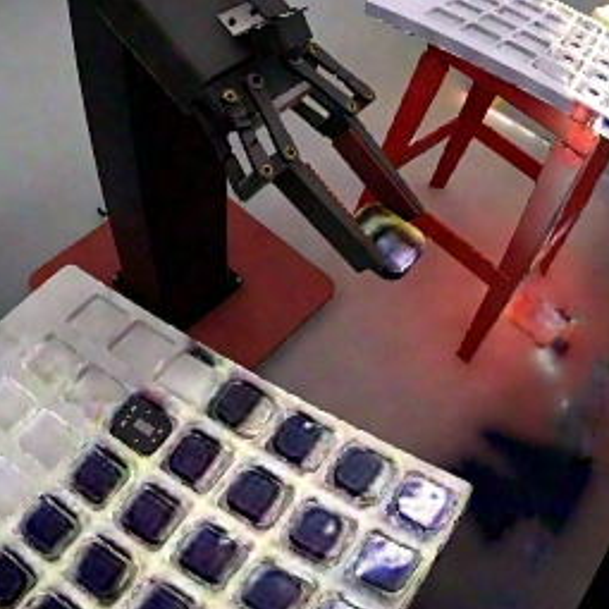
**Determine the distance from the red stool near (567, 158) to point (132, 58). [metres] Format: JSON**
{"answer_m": 0.580}

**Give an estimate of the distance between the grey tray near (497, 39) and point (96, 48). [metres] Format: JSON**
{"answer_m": 0.559}

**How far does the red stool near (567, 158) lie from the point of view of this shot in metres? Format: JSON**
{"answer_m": 0.670}

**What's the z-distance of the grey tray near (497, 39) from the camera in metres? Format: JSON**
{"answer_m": 0.690}

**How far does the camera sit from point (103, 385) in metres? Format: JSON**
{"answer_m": 0.496}

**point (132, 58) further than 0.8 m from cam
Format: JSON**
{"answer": false}

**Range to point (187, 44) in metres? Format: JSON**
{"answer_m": 0.261}

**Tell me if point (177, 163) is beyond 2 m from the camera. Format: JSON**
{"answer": false}

